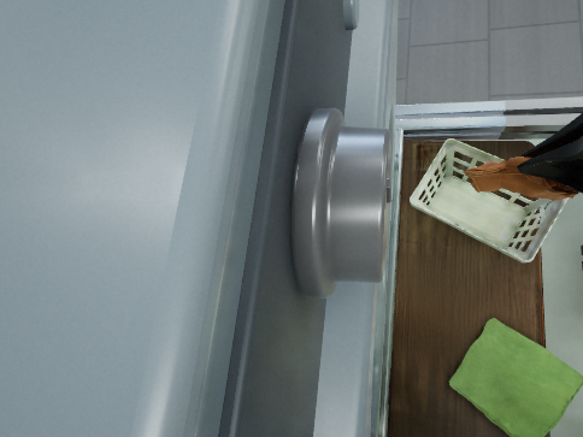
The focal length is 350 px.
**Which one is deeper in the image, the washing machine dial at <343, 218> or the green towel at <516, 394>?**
The green towel

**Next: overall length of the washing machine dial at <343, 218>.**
4.2 centimeters

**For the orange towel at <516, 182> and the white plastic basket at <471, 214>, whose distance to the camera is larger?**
The white plastic basket

